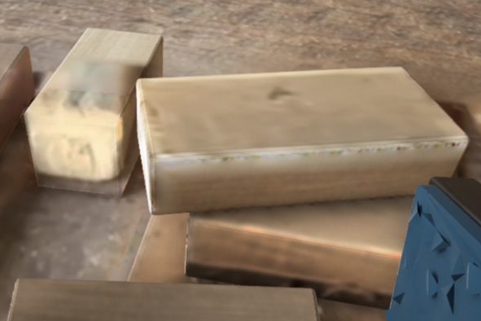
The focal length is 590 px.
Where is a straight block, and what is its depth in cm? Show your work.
Position in the image: (281, 163)
Endpoints: (139, 147), (463, 131)
Apparent span = sqrt((463 - 139)**2 + (147 - 131)**2) = 324 px
True span ~ 5.4 cm
Depth = focal length * true span / apparent span = 590 * 5.4 / 324 = 9.8 cm
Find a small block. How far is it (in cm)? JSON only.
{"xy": [65, 119], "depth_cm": 13.1}
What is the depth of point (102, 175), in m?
0.142
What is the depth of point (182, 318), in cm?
8.9
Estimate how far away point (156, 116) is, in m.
0.095
